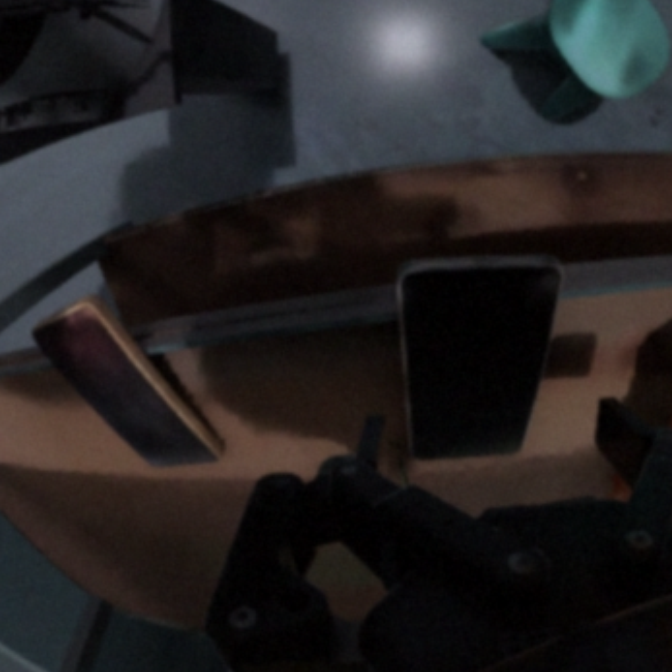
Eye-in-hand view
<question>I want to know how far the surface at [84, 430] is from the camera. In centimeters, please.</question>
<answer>30.7 cm.</answer>
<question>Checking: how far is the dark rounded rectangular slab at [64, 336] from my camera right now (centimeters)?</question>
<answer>21.3 cm.</answer>
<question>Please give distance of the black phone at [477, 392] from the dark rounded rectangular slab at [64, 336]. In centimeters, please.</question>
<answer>24.1 cm.</answer>
